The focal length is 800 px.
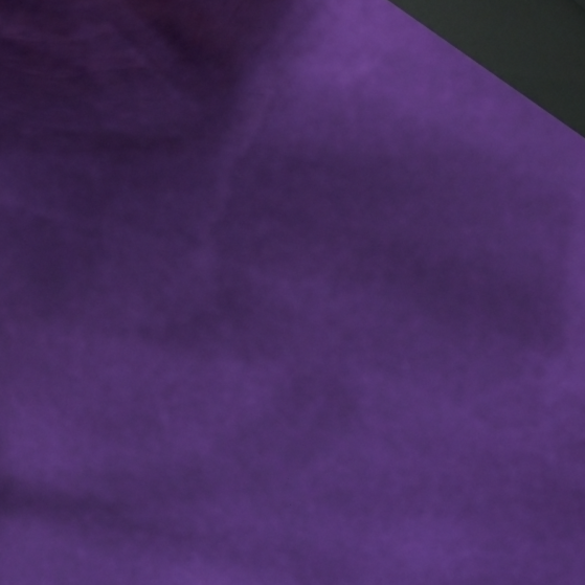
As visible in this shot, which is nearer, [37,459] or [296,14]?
[296,14]

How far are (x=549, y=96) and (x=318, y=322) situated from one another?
11.0 centimetres

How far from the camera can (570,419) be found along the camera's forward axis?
129mm

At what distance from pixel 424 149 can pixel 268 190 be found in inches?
0.98

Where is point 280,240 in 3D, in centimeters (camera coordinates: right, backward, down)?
(-0.2, -12.6, -0.8)

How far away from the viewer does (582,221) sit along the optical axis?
0.12m

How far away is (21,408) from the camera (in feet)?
0.44

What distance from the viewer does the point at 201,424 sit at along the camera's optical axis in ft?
0.43

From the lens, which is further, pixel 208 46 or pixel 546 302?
pixel 546 302

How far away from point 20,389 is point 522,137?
9.0 cm

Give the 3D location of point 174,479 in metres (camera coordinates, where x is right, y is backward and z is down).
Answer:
(-0.020, -0.135, 0.031)

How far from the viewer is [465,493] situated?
0.13 meters

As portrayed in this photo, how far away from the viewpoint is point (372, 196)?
12.3 cm

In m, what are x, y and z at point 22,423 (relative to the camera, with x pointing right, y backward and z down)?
(-0.045, -0.134, 0.022)

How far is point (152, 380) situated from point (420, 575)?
0.06 meters

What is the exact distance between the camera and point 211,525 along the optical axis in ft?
0.45

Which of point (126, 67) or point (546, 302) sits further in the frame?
point (546, 302)

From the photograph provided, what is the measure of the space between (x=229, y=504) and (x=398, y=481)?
1.13 inches

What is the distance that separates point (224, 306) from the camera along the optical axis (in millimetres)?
128

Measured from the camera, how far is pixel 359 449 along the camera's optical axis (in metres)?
0.13

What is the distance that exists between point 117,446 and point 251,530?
0.088 ft
